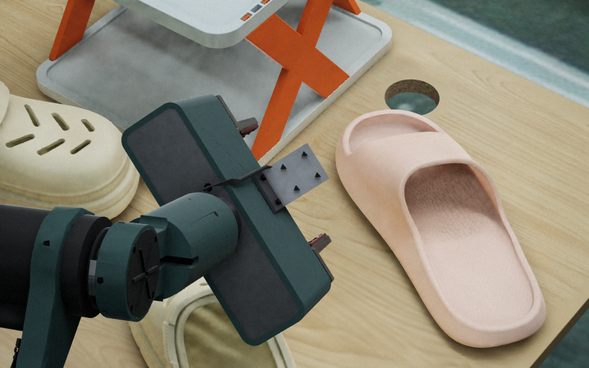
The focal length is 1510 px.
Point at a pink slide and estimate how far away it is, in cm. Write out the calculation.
Pixel: (460, 209)
Edge pixels: (397, 258), (497, 189)
Size in pixels = sqrt((497 - 397)^2 + (258 - 189)^2) = 121 px
True size: about 9.9 cm
Depth = focal length * true size / size in pixels = 1510 * 9.9 / 121 = 123.5 cm
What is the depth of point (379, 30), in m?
1.442
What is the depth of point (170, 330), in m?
1.081
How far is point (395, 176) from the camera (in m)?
1.216
